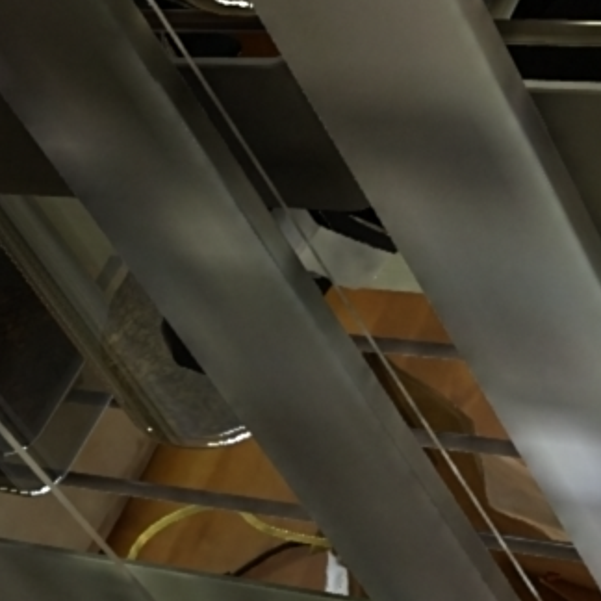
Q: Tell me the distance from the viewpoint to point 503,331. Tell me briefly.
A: 10.1 inches, roughly.
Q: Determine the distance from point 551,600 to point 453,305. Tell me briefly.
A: Estimated: 47.8 inches.
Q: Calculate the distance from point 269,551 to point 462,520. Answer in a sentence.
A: I get 78.8 inches.
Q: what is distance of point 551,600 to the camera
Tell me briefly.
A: Roughly 56.9 inches from the viewpoint.
